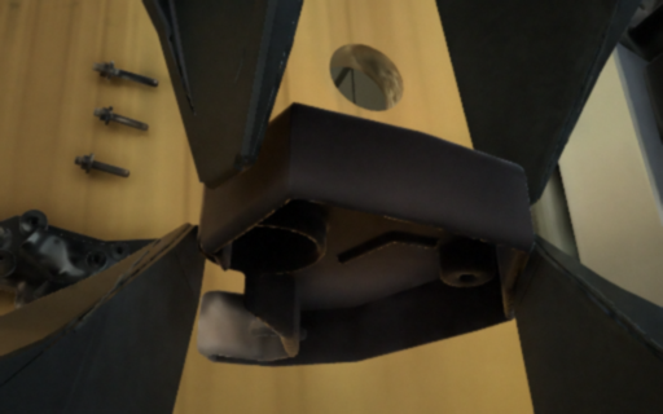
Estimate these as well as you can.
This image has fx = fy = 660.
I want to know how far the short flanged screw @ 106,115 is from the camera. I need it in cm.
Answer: 33.0 cm
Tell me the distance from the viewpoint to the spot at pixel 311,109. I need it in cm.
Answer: 11.0 cm
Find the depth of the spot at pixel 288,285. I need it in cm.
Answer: 17.1 cm
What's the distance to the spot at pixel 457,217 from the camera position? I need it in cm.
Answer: 11.2 cm
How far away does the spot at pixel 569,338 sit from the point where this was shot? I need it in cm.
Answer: 11.0 cm
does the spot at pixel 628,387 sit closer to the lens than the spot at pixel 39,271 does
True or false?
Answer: true
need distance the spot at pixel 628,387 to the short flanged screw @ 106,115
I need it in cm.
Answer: 29.4 cm
